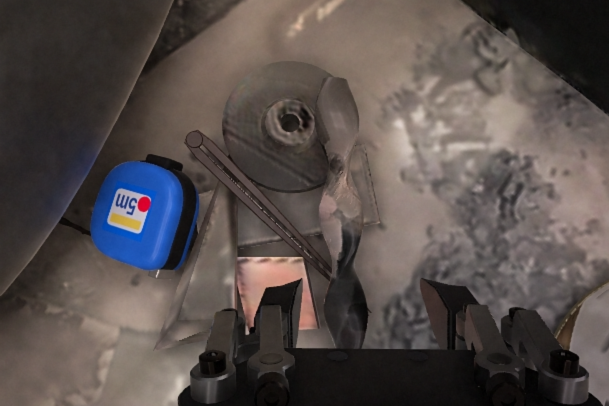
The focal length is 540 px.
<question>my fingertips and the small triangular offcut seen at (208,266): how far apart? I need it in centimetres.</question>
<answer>11.7 centimetres</answer>
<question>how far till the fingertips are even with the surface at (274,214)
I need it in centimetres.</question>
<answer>8.8 centimetres</answer>
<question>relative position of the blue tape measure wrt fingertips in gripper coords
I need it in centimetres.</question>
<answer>11.8 centimetres left, 0.8 centimetres up, 7.0 centimetres forward</answer>
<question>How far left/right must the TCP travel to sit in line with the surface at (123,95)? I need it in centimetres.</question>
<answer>12.7 centimetres left</answer>
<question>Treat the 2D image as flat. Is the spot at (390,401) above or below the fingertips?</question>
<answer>below</answer>
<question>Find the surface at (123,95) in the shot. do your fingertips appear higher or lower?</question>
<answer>lower</answer>
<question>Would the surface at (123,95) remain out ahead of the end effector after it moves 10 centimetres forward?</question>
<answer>no</answer>
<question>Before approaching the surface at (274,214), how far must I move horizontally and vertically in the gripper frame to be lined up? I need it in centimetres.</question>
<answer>4.8 centimetres left, 1.4 centimetres up</answer>
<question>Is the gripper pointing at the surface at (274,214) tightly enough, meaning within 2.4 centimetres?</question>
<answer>no</answer>
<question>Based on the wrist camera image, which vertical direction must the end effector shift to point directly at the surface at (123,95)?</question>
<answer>up</answer>
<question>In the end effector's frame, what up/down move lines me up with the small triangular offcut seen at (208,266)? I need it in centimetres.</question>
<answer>1.6 centimetres down</answer>
